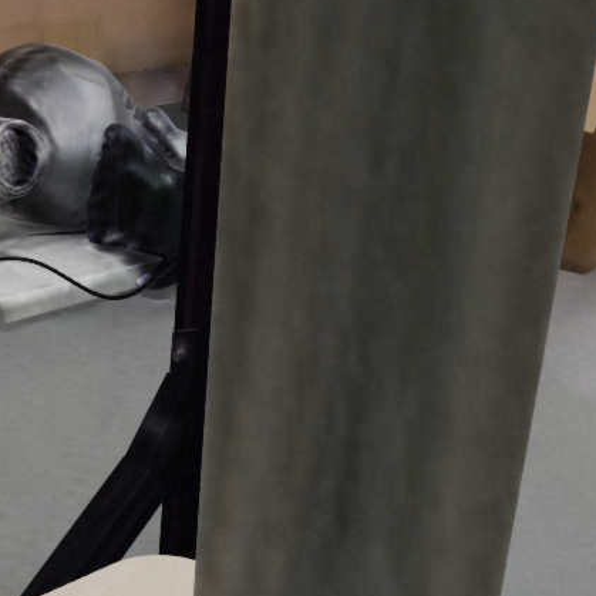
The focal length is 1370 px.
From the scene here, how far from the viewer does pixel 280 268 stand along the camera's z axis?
0.07m

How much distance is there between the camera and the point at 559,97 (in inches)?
2.62

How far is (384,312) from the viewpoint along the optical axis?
0.223 feet

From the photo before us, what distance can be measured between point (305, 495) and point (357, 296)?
0.01 metres

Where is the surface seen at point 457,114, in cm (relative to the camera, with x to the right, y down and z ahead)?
(0.7, -0.9, 6.4)

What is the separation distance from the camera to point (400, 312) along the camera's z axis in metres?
0.07

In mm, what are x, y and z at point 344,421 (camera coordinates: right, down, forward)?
(2, 6, 71)

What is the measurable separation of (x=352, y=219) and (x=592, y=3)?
0.01 m

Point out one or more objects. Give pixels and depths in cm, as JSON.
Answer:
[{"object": "utensil stand", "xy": [403, 9], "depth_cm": 6.2}]

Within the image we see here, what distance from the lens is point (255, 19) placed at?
0.07 m

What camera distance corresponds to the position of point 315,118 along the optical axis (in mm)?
65

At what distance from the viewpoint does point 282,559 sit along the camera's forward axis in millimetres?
75

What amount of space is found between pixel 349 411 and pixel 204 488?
1.4cm

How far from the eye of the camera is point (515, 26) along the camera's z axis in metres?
0.06
